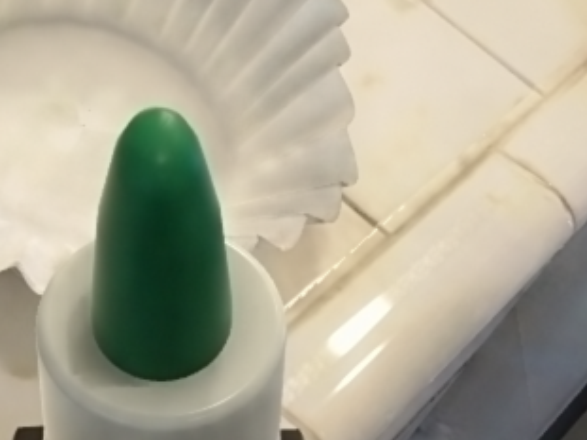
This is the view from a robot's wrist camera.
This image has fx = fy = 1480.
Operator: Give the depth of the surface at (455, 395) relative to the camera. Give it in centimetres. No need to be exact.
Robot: ~83 cm
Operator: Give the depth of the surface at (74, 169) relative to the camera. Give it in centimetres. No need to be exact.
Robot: ~48 cm
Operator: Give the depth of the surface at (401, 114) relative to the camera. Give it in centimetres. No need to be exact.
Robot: ~55 cm
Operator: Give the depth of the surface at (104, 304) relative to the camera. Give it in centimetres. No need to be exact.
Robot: ~14 cm
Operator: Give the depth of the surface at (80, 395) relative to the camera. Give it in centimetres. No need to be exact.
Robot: ~14 cm
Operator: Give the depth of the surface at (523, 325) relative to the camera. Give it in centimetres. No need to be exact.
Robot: ~77 cm
